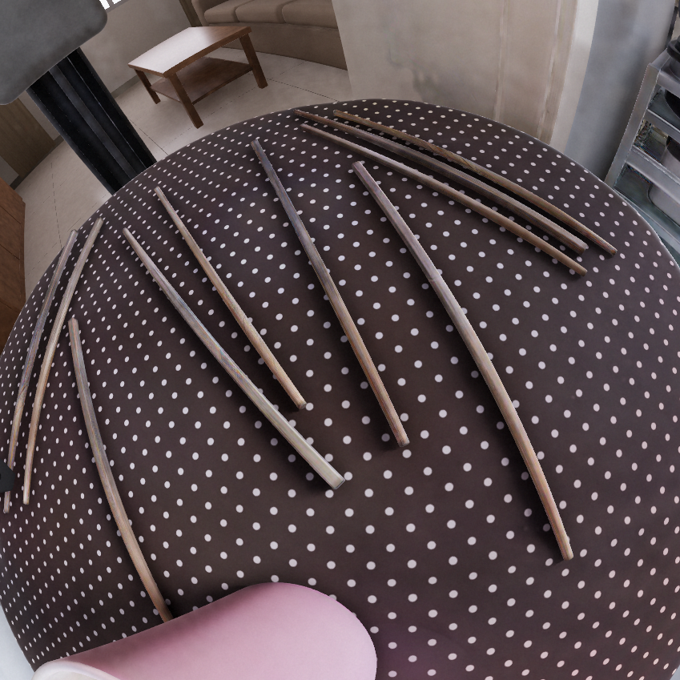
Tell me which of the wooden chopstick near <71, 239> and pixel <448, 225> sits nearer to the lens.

pixel <448, 225>

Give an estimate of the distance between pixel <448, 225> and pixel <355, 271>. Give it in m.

0.06

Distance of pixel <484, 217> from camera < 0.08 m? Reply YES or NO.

NO

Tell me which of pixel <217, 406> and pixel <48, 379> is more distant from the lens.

pixel <48, 379>

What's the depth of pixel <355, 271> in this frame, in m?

0.19

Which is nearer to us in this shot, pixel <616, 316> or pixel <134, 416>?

pixel <616, 316>

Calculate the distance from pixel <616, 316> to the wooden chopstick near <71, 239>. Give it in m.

0.42

